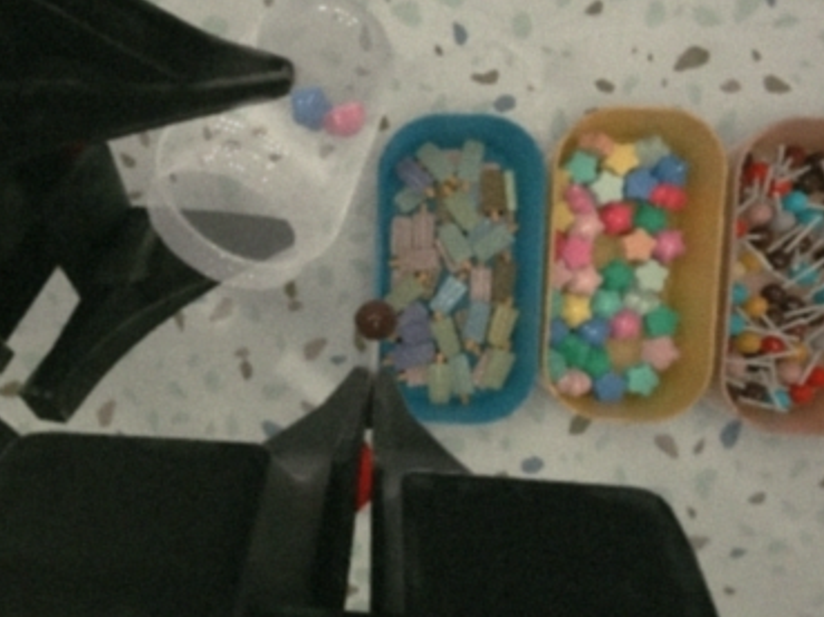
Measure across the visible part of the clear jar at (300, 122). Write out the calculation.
Physical size ≈ 13.5 cm
Endpoints: (184, 261), (382, 26)
Size in the image = √((382 - 184)² + (261 - 26)²) = 307 px
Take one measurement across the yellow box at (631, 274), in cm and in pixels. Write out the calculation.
Physical size ≈ 19.5 cm
Endpoints: (625, 422), (638, 107)
Size in the image = √((638 - 625)² + (422 - 107)²) = 315 px
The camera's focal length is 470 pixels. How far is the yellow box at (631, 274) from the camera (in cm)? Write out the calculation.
Depth = focal length × physical size / size in the image = 470 × 19.5 / 315 = 29.1 cm
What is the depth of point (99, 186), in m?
0.20
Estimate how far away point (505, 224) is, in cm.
32.3
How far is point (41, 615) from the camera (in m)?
0.03
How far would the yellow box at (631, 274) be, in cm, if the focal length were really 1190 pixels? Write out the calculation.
Depth = focal length × physical size / size in the image = 1190 × 19.5 / 315 = 73.7 cm
